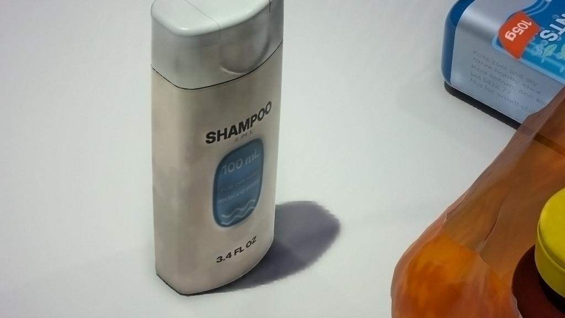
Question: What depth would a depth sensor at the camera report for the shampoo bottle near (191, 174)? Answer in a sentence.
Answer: The distance between the lens and the shampoo bottle near (191, 174) is 0.672 meters.

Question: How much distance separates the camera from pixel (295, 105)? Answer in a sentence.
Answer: Looking through the camera, pixel (295, 105) is about 0.788 meters away.

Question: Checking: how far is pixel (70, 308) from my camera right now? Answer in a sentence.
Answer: The distance between the lens and pixel (70, 308) is 0.706 meters.

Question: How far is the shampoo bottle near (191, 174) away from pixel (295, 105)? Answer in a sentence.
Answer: The shampoo bottle near (191, 174) and pixel (295, 105) are 0.124 meters apart.

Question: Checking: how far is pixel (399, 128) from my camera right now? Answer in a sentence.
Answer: Pixel (399, 128) has a depth from the camera of 0.780 meters.

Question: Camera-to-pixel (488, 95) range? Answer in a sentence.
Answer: Pixel (488, 95) appears at a camera distance of 0.779 meters.

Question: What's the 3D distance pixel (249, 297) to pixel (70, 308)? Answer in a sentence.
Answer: The distance from pixel (249, 297) to pixel (70, 308) is 0.062 meters.

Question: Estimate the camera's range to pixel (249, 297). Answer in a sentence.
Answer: From where the picture was taken, pixel (249, 297) is about 0.712 meters away.

